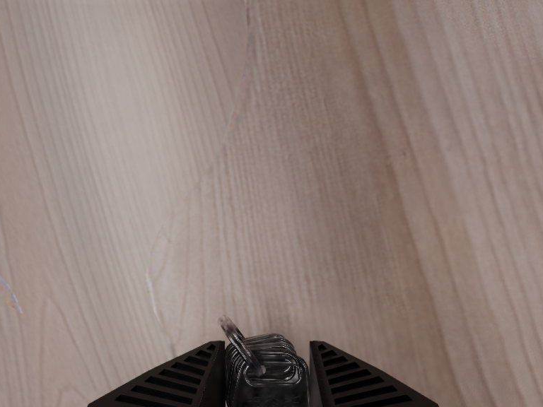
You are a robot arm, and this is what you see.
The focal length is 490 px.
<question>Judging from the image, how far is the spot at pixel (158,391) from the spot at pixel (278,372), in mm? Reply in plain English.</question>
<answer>Around 40 mm, point to point.</answer>
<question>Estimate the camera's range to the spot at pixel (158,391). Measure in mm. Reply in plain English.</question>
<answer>The camera is 115 mm from the spot at pixel (158,391).</answer>
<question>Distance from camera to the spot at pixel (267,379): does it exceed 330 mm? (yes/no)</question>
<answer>No.</answer>
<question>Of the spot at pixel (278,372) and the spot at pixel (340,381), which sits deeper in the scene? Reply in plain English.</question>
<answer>The spot at pixel (278,372) sits farther back.</answer>
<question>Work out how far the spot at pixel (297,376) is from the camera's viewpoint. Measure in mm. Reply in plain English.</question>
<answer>That's 139 mm.</answer>
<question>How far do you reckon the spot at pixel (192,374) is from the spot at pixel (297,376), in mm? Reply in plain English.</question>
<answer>approx 33 mm</answer>
